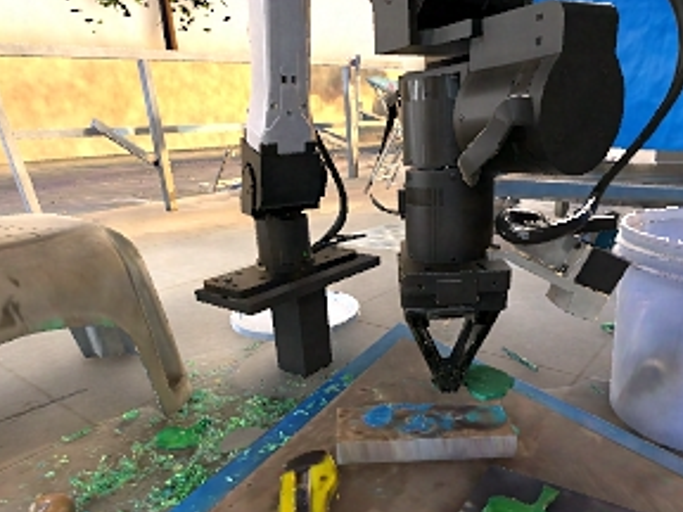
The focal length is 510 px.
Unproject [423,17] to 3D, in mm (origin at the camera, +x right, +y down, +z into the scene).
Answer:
(45, -118, 288)

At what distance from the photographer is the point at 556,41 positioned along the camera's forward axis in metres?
0.226

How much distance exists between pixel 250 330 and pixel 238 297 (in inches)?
9.61

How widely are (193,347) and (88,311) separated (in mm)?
278

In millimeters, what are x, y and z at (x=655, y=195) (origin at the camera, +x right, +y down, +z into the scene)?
(618, -105, 984)

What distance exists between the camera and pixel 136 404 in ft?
1.967

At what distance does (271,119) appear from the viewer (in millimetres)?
531

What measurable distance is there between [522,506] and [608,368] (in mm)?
382

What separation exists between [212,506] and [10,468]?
0.265 metres

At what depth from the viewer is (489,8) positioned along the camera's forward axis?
0.298 meters

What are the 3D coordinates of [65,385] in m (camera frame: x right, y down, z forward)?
(-0.353, 0.177, 0.662)

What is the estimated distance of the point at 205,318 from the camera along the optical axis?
0.873 m

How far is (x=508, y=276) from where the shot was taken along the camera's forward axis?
0.948 feet

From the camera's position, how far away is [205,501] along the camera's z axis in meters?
0.363

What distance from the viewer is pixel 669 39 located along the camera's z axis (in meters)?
0.948

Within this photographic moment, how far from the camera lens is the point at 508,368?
62.0 centimetres
